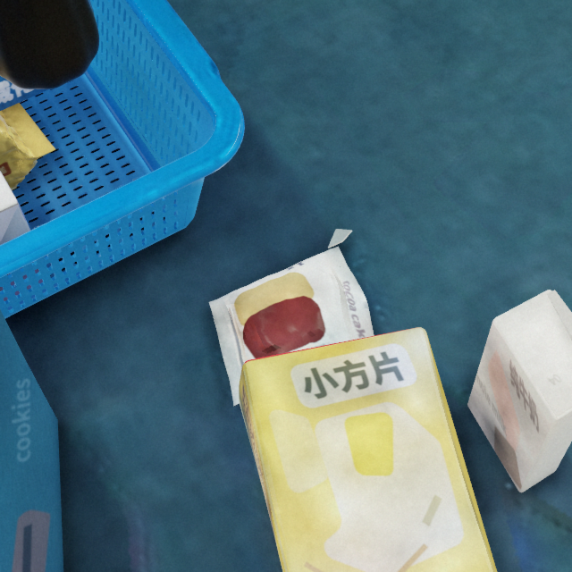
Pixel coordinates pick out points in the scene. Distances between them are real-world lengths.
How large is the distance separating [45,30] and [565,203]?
360mm

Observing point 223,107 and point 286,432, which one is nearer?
point 286,432

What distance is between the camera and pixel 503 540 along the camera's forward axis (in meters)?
0.58

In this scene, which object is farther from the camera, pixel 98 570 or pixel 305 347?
pixel 305 347

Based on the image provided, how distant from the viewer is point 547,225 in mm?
688

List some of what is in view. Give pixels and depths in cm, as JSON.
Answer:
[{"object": "white drink carton", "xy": [519, 369], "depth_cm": 52.4}, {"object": "blue basket", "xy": [164, 97], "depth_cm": 66.5}]

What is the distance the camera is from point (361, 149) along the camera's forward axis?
724 millimetres

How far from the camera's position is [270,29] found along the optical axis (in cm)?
78.5

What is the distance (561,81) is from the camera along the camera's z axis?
0.75 m

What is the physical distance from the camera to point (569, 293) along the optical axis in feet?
2.17

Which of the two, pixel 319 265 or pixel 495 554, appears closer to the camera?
pixel 495 554

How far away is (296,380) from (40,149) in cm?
25.4

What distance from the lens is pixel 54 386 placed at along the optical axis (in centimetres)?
63.7

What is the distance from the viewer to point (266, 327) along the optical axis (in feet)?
2.04

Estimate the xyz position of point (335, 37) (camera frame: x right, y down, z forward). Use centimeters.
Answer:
(3.7, -18.4, 77.9)

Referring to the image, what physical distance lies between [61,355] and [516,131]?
0.34 meters

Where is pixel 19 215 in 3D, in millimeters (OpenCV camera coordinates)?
(-153, -40, 603)

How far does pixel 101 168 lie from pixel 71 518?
243 millimetres
